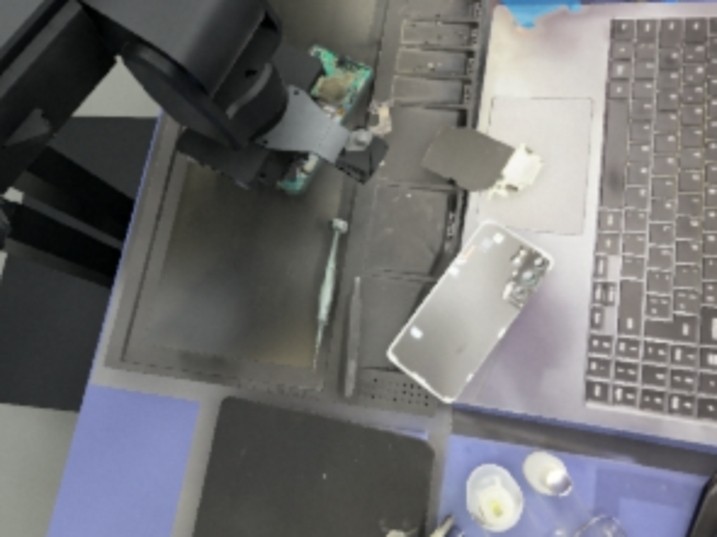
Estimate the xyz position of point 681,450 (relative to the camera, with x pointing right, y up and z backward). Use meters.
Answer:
(0.240, -0.135, -0.388)

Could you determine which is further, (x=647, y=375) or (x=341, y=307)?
(x=341, y=307)

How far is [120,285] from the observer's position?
512 mm

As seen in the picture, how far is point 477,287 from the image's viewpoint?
1.418 ft

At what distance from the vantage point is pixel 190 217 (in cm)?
51.1

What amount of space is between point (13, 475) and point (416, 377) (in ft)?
4.119

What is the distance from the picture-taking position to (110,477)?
468 millimetres

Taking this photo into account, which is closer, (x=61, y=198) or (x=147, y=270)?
(x=147, y=270)

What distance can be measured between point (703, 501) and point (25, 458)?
1.389 metres

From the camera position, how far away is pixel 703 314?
38.3cm

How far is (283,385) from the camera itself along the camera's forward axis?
1.470ft

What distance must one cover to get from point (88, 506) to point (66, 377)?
0.673 meters

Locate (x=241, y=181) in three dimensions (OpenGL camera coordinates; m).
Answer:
(-0.076, 0.058, -0.366)

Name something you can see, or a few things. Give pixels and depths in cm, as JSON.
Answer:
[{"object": "black work mat", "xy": [183, 312], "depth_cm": 48.8}, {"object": "phone back cover", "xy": [494, 263], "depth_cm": 43.4}]

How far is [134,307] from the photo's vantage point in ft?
1.624

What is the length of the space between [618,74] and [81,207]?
0.797m

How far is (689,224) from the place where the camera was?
40.2 cm

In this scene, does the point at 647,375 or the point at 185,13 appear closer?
the point at 185,13
